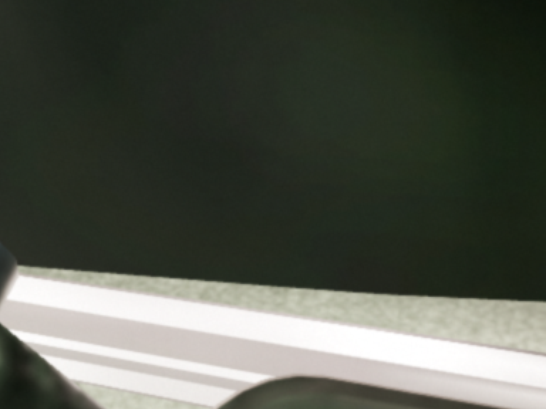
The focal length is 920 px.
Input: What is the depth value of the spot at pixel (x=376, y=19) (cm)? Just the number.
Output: 50.2
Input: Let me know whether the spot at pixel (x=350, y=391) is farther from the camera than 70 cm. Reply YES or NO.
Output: NO
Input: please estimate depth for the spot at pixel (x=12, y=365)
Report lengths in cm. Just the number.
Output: 19.6
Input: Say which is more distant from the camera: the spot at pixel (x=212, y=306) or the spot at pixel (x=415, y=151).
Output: spot at pixel (x=212, y=306)
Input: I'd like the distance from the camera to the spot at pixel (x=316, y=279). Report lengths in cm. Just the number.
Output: 71.3
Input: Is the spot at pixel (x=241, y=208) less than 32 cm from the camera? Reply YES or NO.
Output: NO
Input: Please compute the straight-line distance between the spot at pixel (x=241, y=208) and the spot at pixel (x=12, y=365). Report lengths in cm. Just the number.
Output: 46.8
